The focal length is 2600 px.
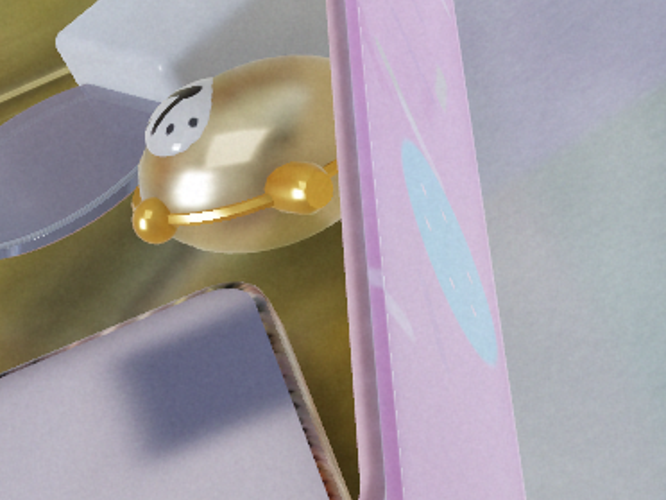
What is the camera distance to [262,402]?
1.347 ft

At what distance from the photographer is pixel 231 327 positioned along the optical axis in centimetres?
43.2

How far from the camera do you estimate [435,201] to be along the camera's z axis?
0.406 m

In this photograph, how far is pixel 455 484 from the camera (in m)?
0.338

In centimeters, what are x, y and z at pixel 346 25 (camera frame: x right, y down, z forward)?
(0.2, -3.3, 37.9)

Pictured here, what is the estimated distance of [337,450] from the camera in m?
0.412

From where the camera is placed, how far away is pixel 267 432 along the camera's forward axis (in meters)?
0.403

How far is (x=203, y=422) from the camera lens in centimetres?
41.4

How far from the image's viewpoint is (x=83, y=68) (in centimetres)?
52.0

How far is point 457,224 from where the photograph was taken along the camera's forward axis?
1.368ft
